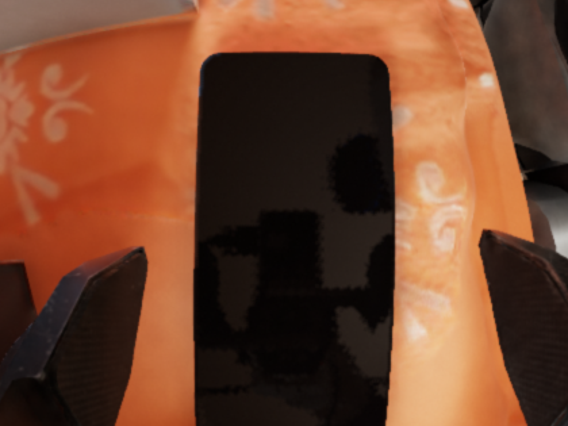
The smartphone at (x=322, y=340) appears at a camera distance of 14.7cm.
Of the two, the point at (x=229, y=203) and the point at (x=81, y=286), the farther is the point at (x=229, y=203).
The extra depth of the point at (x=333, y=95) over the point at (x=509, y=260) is 6.7cm.
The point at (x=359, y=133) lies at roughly 15.2cm from the camera.
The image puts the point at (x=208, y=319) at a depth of 14.7cm.
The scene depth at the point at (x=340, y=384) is 14.6cm.
